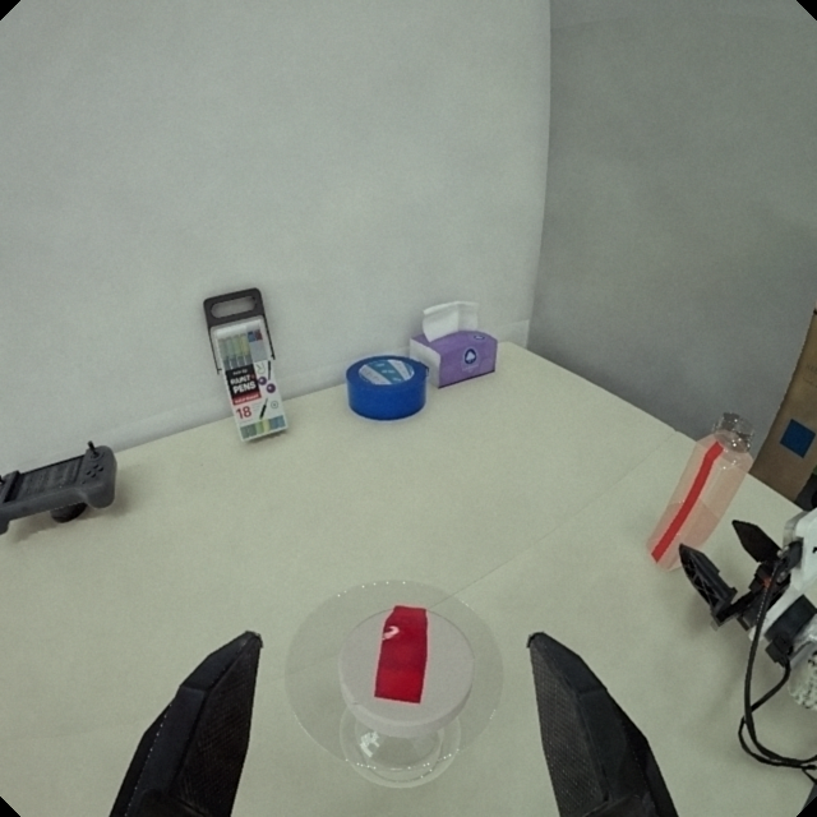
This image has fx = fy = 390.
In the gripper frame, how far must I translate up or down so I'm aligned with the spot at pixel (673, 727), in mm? down: 202 mm
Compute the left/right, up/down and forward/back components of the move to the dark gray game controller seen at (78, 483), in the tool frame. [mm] left: 364 mm, then down: 92 mm, then forward: 212 mm
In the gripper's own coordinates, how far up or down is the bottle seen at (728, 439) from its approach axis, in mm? down: 13 mm
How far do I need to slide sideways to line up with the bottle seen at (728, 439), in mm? right: 260 mm
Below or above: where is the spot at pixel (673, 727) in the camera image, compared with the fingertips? below
